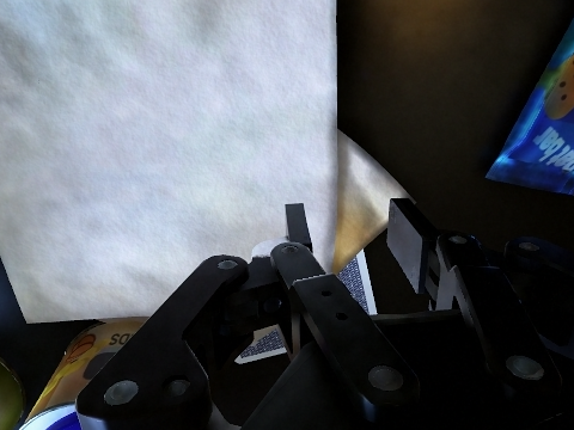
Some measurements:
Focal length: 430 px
Question: Looking at this photo, what's the depth of the napkin at 359,191?
[A] 35 cm
[B] 21 cm
Answer: [B]

Question: Determine the distance from the napkin at 359,191 to pixel 419,289.
[A] 8 cm
[B] 15 cm
Answer: [A]

Question: Looking at this photo, what's the depth of the blue snack packet at 559,141?
[A] 41 cm
[B] 13 cm
[C] 20 cm
[D] 28 cm
Answer: [C]

Question: How far off is pixel 419,289 from whoever took this picture?
[A] 28 cm
[B] 14 cm
Answer: [B]

